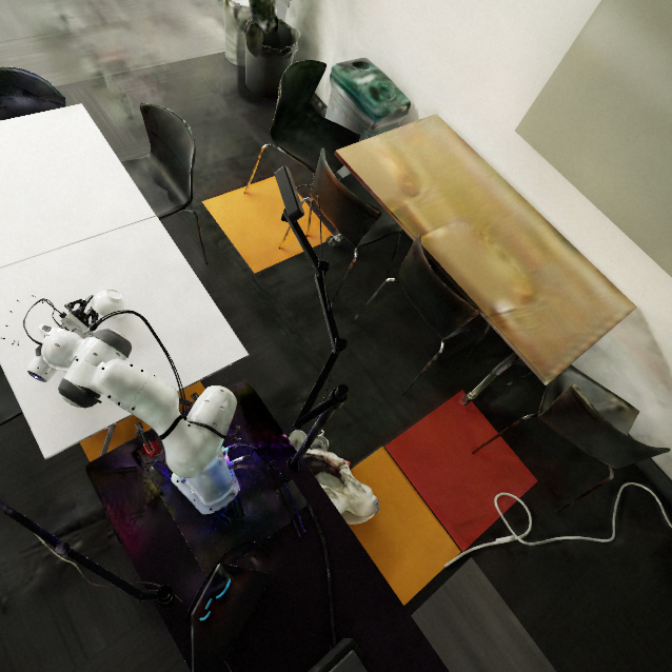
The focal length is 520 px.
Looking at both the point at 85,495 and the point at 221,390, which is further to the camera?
the point at 85,495

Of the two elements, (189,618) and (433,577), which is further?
(433,577)

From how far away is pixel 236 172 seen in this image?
11.243ft

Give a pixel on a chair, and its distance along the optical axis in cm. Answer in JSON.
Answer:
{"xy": [297, 136], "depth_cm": 312.5}

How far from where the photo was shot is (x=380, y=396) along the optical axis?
2.90 meters

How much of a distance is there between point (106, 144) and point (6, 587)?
6.227ft

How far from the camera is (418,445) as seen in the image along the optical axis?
281.5 cm

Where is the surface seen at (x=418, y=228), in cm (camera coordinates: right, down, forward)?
(40.4, -53.0, 255.4)

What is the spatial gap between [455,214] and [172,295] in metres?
1.48

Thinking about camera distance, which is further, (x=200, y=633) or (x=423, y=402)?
(x=423, y=402)

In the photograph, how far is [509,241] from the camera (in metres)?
2.67

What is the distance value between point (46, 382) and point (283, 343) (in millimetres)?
1336

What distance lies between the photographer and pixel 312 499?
1.75 metres

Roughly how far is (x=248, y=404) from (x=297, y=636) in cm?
72.3

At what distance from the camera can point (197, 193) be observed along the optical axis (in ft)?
10.69

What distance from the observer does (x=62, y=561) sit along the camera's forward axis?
2157mm

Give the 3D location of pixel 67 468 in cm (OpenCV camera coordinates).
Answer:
(-119.5, 58.7, 232.6)

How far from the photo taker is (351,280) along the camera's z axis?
10.600 feet
